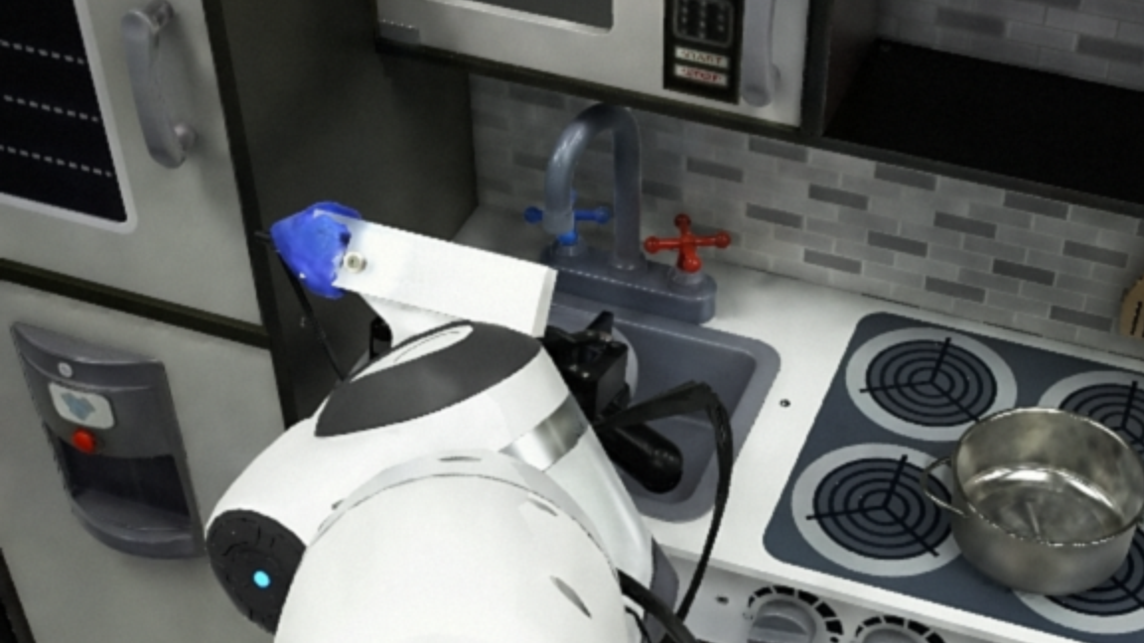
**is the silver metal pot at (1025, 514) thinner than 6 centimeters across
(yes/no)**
no

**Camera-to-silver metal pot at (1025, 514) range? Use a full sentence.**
The silver metal pot at (1025, 514) sits 108 centimeters from the camera.

